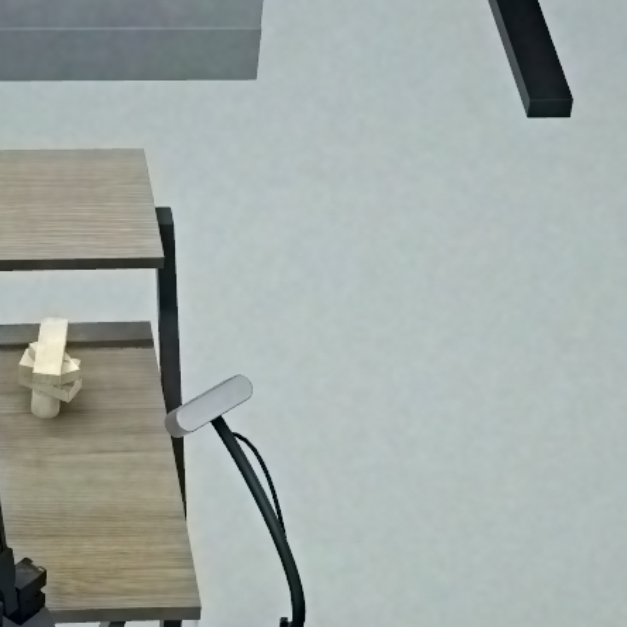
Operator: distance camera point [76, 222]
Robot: 3.82 m.
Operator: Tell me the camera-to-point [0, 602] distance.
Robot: 3.33 m.
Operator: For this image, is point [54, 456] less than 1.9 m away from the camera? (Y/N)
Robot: N.
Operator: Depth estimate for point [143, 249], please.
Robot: 3.79 m.
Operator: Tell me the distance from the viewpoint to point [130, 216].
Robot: 3.83 m.
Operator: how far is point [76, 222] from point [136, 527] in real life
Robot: 0.37 m.
